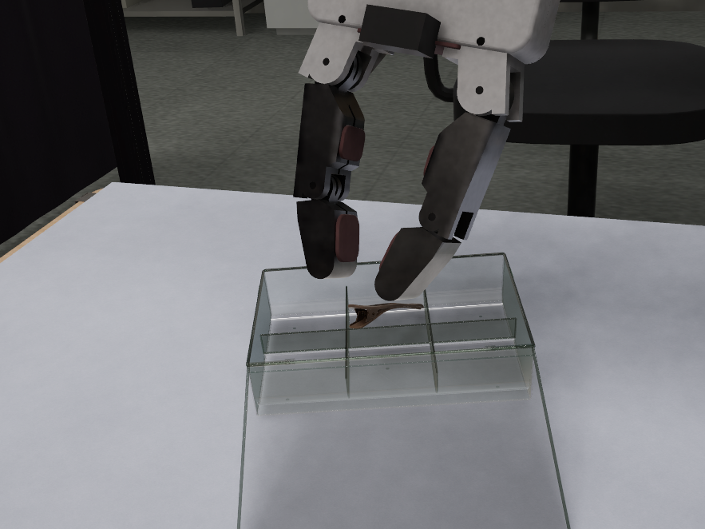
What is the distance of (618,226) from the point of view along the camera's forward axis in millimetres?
784

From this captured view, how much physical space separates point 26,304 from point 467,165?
399 millimetres

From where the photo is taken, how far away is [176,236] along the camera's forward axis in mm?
830

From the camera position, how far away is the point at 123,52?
2.04m

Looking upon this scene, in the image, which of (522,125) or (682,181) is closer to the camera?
(522,125)

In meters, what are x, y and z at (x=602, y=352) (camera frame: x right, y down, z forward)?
(0.170, 0.060, 0.622)

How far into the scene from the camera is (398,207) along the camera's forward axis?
0.85 metres

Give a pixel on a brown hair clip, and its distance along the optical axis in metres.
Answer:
(364, 318), 0.635 metres

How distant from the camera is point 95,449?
569mm

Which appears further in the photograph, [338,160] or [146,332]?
[146,332]

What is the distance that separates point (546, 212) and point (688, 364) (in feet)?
5.55

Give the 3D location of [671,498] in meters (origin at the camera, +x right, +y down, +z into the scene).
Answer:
(0.174, 0.127, 0.497)

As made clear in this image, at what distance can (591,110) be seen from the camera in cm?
149.5

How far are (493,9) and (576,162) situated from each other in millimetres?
1260

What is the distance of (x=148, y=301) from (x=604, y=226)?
1.283 feet

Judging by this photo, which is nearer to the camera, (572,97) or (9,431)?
(9,431)

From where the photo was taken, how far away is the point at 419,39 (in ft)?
1.73

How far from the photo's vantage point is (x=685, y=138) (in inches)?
58.28
